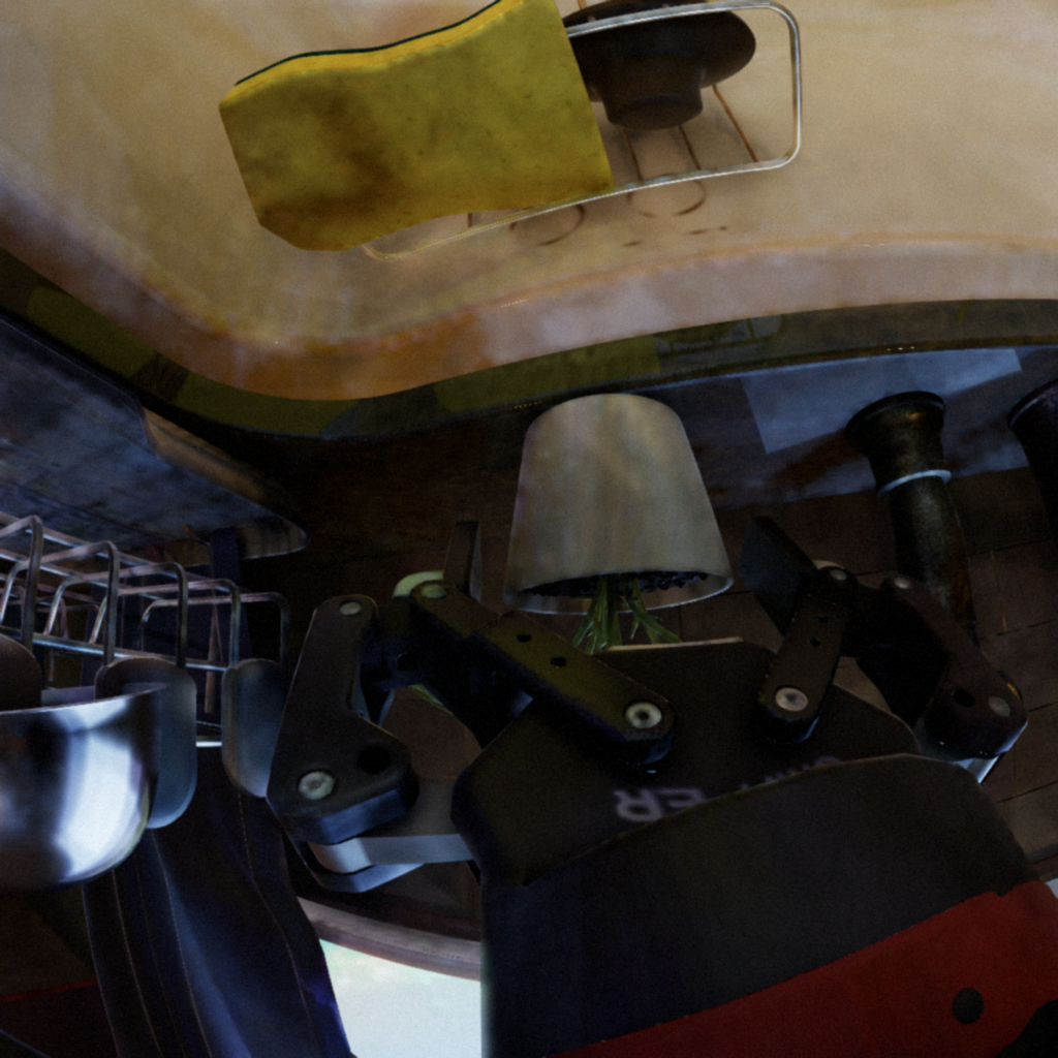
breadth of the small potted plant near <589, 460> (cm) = 6.5
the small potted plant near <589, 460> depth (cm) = 15.7
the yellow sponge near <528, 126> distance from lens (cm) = 12.6
